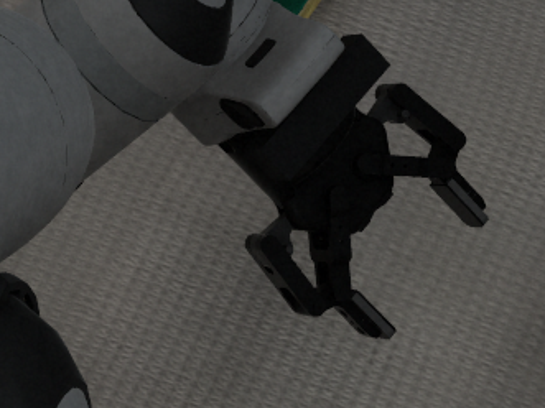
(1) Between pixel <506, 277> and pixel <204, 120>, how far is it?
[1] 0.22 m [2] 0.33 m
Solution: [2] 0.33 m
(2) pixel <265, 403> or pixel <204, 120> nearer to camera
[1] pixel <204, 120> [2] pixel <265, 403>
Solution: [1] pixel <204, 120>
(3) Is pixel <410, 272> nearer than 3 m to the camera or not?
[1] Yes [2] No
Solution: [1] Yes
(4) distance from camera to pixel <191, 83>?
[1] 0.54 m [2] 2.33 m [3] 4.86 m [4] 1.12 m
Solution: [4] 1.12 m
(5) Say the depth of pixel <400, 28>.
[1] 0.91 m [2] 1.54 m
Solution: [2] 1.54 m
